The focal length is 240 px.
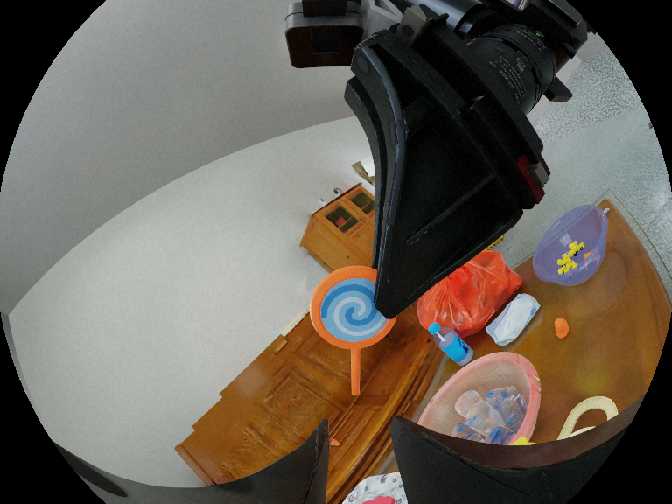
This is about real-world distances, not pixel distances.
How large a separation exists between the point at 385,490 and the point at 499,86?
0.59m

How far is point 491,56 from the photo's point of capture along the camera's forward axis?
6.8cm

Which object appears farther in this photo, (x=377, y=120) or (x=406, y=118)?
(x=377, y=120)

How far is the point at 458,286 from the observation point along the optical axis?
57.0cm

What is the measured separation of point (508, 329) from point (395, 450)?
53.9 centimetres

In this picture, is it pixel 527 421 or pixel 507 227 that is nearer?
pixel 507 227

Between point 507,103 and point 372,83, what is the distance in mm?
56

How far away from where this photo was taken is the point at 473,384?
373 millimetres

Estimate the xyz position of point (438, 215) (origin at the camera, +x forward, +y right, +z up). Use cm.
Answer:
(8.9, 4.2, 1.5)

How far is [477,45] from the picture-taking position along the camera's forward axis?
73 millimetres

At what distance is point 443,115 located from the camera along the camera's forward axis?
76 mm

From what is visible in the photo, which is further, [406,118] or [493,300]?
[493,300]

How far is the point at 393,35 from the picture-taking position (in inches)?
2.52

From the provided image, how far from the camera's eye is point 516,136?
7.4cm

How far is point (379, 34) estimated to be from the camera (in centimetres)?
6.4

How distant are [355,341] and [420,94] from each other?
0.376ft

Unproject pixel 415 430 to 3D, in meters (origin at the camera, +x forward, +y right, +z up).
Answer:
(0.064, 0.028, -0.064)
